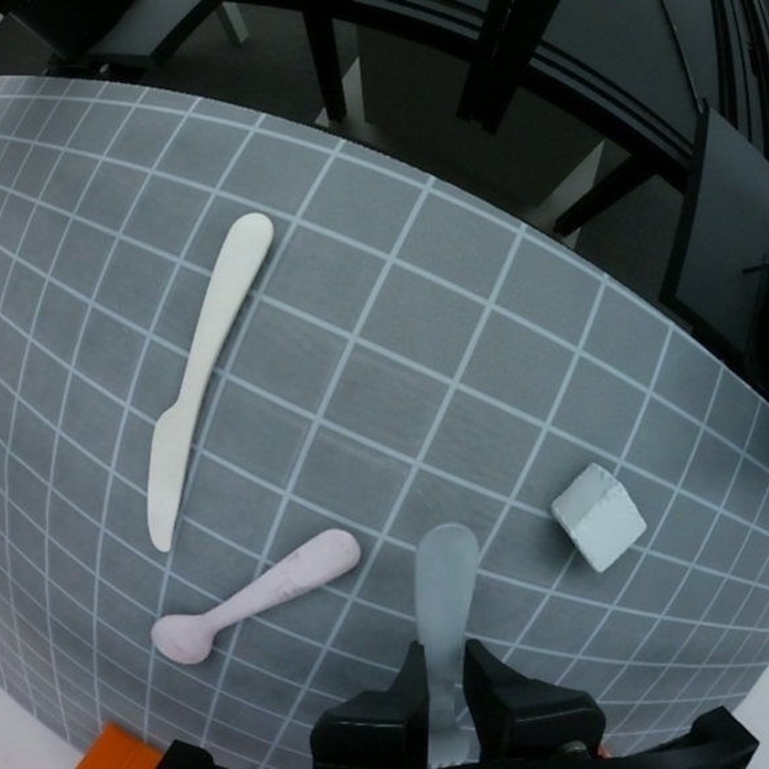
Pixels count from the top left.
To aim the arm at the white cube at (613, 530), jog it 76mm right and 45mm up.
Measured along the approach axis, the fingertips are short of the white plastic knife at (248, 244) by 12mm.
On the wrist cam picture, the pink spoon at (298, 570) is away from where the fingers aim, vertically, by 23mm up.
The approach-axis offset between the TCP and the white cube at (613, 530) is 16mm.
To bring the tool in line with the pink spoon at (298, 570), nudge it left.
